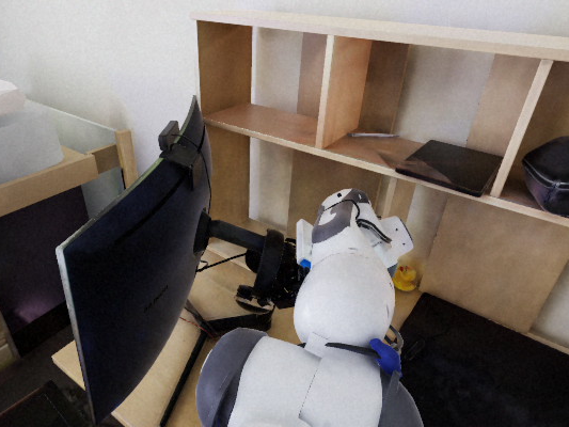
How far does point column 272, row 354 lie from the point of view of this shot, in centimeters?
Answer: Roughly 36.4 cm
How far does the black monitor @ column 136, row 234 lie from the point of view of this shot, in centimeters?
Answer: Roughly 60.1 cm
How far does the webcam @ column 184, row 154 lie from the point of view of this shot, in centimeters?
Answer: Roughly 77.5 cm
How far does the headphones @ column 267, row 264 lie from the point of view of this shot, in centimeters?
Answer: Roughly 87.8 cm
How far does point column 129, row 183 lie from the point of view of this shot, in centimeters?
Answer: Roughly 179.4 cm
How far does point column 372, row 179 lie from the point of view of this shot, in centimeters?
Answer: Roughly 117.8 cm
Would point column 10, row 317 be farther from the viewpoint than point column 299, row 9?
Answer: Yes
